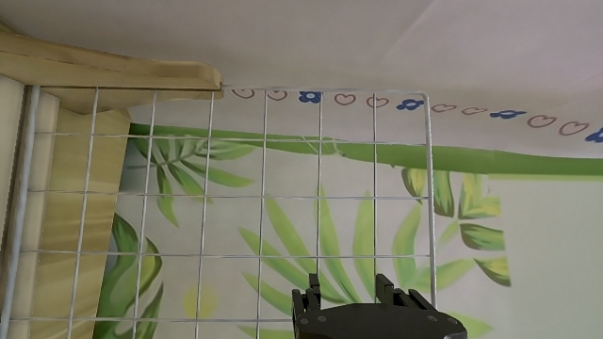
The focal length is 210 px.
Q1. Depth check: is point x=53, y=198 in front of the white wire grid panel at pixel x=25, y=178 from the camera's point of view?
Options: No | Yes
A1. No

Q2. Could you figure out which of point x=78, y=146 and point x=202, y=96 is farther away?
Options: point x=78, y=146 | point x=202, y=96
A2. point x=78, y=146

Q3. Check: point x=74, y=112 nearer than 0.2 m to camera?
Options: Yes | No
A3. No

